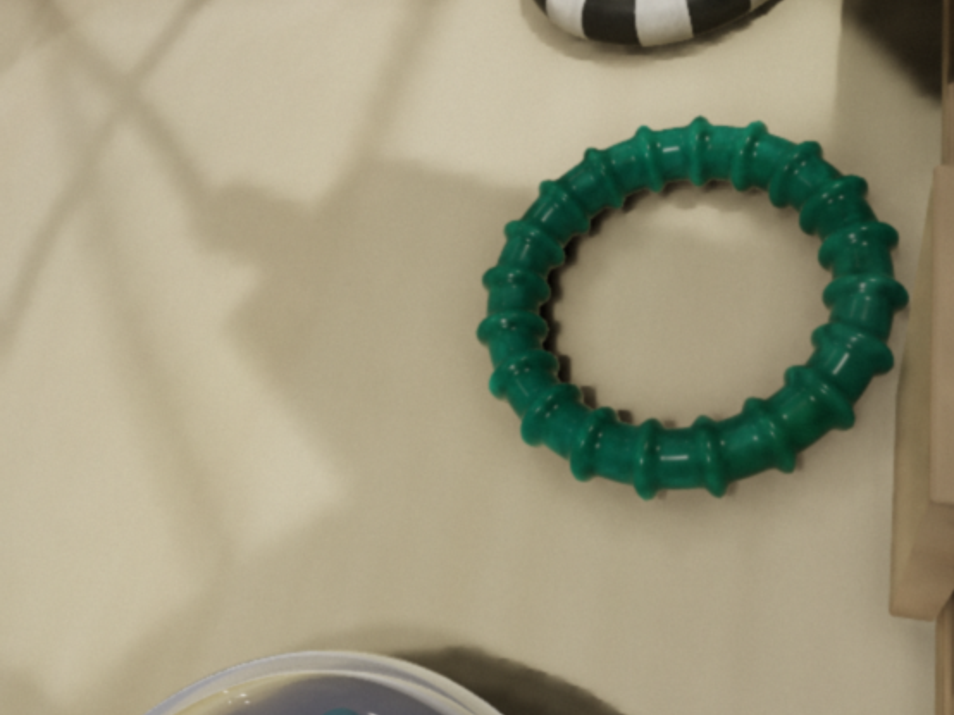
Quick check: width of the dark green ring at pixel 879,297? Answer in mm. Just the number. 60
